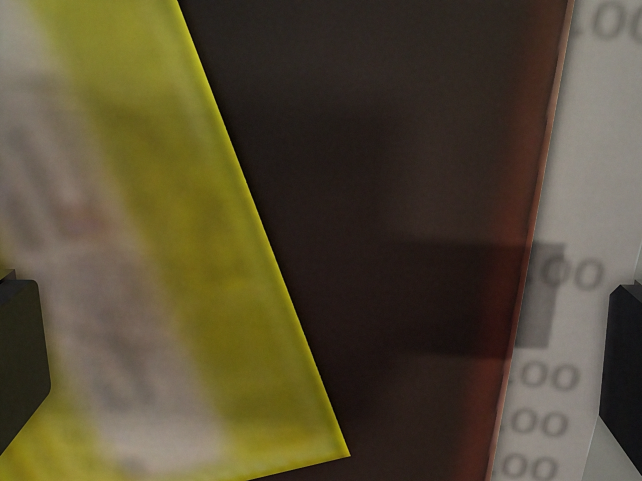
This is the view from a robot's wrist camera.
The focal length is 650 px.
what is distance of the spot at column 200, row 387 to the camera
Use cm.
approx. 8.8 centimetres
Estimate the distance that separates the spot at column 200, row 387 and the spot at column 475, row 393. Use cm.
approx. 3.7 centimetres
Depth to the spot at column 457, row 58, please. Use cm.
approx. 7.3 centimetres
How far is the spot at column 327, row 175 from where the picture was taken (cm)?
approx. 7.8 centimetres
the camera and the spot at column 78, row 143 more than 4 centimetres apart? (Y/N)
Y
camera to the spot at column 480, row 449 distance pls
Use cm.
approx. 9.0 centimetres
